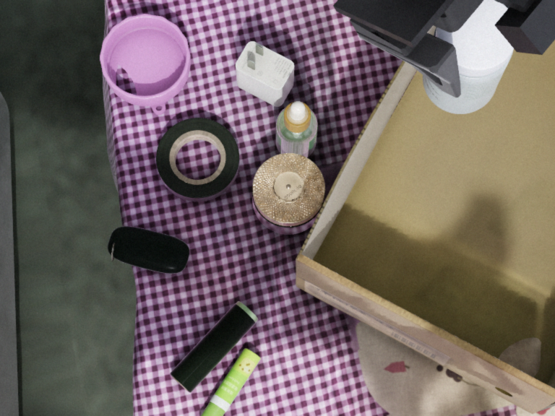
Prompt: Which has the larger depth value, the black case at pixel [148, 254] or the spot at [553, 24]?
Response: the black case at pixel [148, 254]

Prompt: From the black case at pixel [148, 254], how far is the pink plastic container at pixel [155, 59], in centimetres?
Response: 15.8 cm

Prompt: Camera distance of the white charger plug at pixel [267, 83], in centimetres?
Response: 109.4 cm

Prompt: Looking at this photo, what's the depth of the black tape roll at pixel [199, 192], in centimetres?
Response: 110.6 cm

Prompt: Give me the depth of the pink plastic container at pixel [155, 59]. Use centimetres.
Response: 114.2 cm

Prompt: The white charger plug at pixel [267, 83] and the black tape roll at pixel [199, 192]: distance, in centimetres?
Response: 9.7 cm

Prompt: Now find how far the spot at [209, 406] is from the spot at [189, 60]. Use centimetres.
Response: 26.4 cm

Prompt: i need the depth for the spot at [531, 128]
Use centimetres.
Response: 113.0 cm

